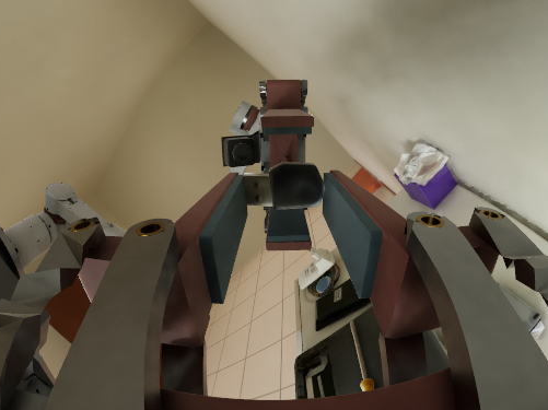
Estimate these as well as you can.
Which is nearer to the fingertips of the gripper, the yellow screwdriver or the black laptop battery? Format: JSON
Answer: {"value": "yellow screwdriver"}
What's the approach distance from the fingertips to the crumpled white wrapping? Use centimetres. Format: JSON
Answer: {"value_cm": 30.8}
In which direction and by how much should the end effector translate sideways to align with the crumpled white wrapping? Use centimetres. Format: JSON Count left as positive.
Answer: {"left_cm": -27.7}
